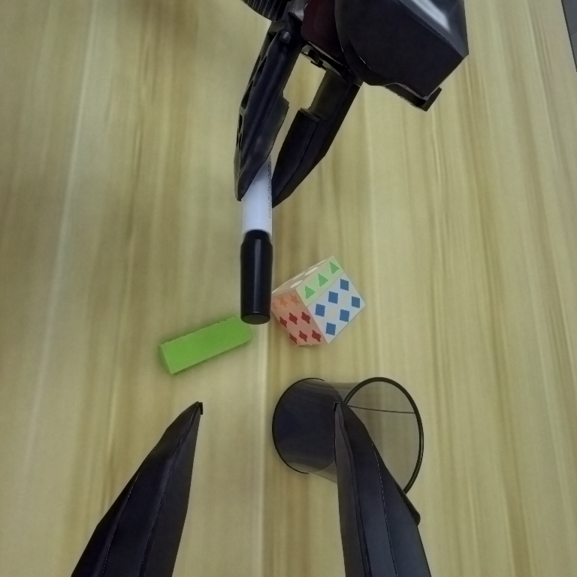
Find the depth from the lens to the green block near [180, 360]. 10.7 inches
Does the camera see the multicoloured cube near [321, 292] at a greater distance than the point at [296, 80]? No
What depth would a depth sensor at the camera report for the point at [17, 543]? 8.6 inches
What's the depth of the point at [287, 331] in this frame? 13.2 inches
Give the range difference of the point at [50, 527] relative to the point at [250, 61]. -6.1 inches
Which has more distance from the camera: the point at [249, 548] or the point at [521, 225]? The point at [521, 225]
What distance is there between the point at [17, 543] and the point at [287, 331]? 9.1 inches
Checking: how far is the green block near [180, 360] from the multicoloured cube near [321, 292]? 4.9 inches
